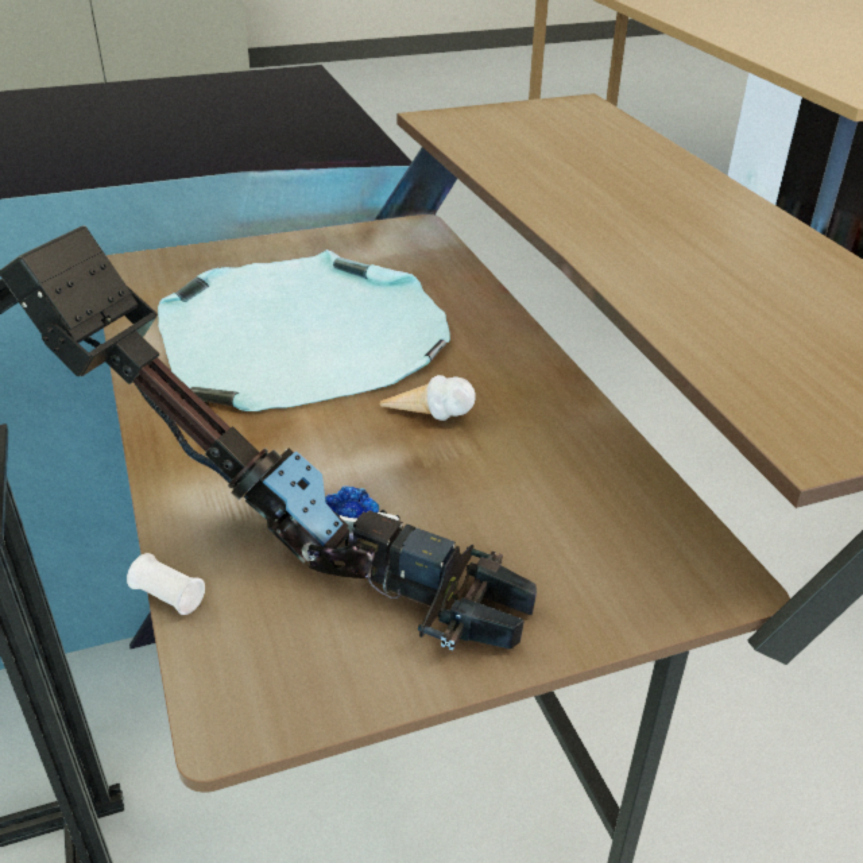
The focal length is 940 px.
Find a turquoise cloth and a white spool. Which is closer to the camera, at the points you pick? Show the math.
Turquoise cloth: pixel (242, 343), depth: about 102.1 cm
White spool: pixel (184, 591), depth: about 69.4 cm
Comparison: 69.4 < 102.1
Answer: white spool
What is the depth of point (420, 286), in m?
1.131
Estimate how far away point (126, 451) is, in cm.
87.2
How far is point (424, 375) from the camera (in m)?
0.982
